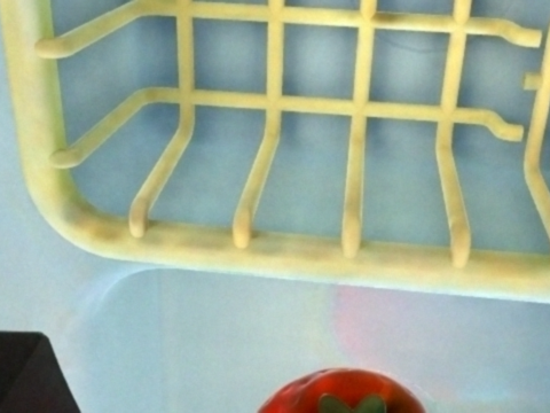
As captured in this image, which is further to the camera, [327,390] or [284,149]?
[284,149]

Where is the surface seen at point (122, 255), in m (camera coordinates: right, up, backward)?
(-0.035, -0.011, -0.165)

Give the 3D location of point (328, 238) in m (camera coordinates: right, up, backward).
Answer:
(0.012, -0.007, -0.162)

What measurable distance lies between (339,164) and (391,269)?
0.053 m

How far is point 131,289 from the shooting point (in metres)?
0.217

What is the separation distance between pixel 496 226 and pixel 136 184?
0.309ft

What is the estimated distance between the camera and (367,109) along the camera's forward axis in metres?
0.195

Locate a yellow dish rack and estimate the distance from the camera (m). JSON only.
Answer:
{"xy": [205, 248], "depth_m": 0.161}

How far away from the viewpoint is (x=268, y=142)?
19.3 cm

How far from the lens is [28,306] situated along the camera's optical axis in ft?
0.602

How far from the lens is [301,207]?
181 mm

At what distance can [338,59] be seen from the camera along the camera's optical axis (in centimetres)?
19.9

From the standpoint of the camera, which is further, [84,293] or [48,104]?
[84,293]

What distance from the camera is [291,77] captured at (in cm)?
20.3

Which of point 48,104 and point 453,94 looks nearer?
point 48,104

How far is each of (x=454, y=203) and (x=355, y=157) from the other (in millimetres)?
32

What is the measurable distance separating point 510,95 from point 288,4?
2.66 inches

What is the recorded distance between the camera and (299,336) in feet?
0.814
